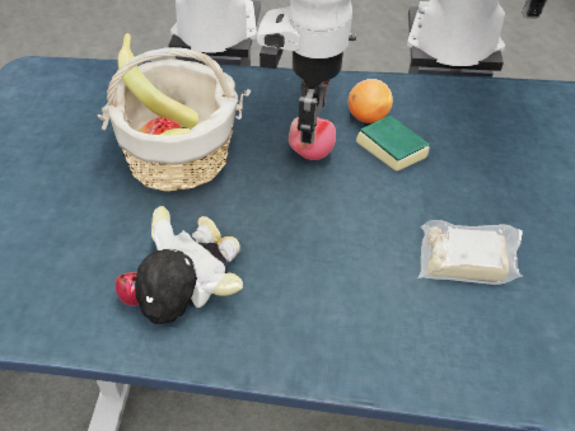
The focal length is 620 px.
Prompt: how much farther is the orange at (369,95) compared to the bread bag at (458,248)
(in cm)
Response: 19.6 cm

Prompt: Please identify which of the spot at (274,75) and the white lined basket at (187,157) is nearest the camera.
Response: the white lined basket at (187,157)

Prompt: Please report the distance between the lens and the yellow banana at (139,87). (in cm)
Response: 99.5 cm

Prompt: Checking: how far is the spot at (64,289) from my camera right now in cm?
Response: 87.9 cm

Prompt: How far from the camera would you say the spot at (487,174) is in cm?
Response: 106.7 cm

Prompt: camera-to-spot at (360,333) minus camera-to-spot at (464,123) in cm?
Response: -30.6 cm

